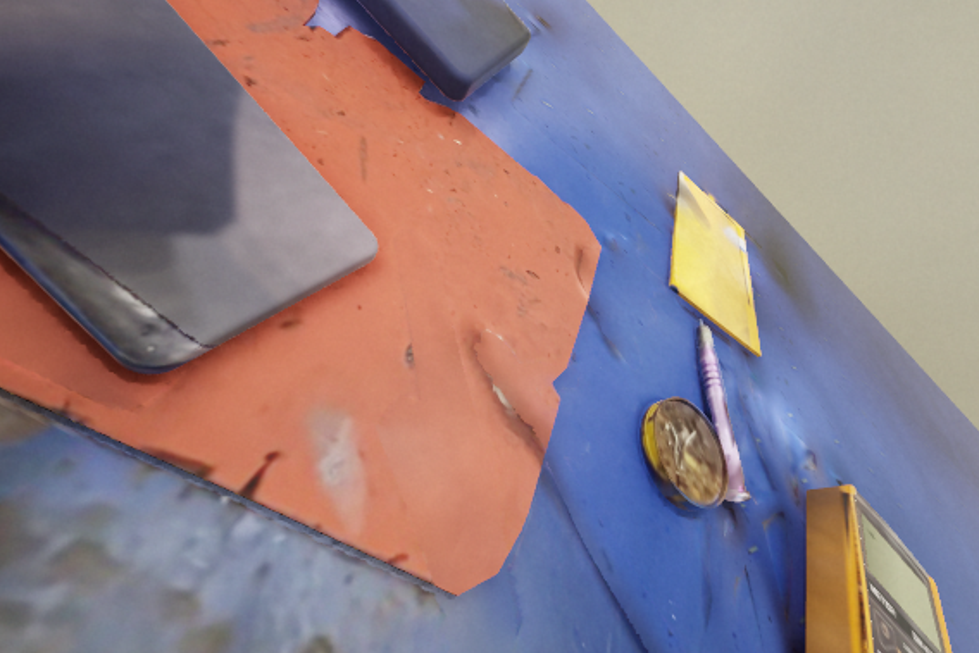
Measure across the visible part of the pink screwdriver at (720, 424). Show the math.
Actual size ≈ 10.5 cm
Edge pixels: (697, 327), (738, 501)
Size in pixels = sqrt((738 - 697)^2 + (501 - 327)^2) = 179 px
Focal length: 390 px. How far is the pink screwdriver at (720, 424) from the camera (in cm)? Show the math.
Distance = focal length * actual size / size in pixels = 390 * 10.5 / 179 = 22.9 cm
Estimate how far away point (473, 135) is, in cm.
20.6
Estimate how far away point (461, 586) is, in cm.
11.0
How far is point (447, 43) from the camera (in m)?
0.188
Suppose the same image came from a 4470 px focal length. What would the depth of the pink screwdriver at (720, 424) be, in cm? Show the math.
Distance = focal length * actual size / size in pixels = 4470 * 10.5 / 179 = 262.2 cm
